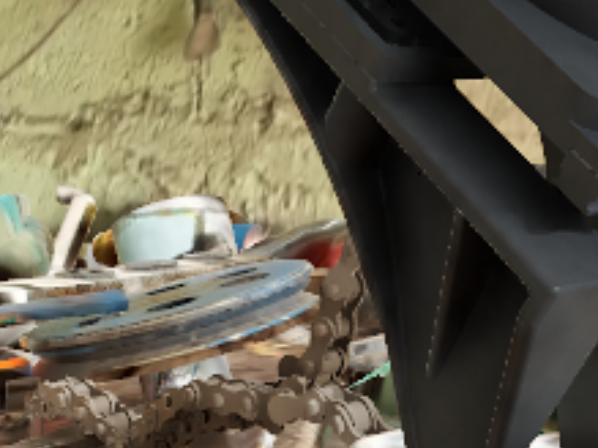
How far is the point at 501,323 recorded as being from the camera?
0.792ft

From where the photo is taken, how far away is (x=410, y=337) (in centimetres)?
26.2

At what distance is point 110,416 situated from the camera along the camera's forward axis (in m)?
0.537

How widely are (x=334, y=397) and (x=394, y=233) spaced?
0.181m

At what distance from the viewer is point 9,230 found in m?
0.951

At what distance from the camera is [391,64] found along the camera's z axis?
0.233m

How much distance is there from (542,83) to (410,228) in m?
0.051

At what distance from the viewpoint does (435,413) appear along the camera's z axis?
0.260 m

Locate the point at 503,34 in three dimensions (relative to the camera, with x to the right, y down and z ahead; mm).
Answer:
(34, -31, 221)

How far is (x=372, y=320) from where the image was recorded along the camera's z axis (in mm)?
875

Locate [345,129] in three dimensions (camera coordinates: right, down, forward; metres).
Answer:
(0.009, -0.018, 0.252)

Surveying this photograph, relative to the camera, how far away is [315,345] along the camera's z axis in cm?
44.6

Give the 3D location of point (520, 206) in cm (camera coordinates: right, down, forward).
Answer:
(3.7, -0.3, 22.2)

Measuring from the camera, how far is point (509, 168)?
231mm
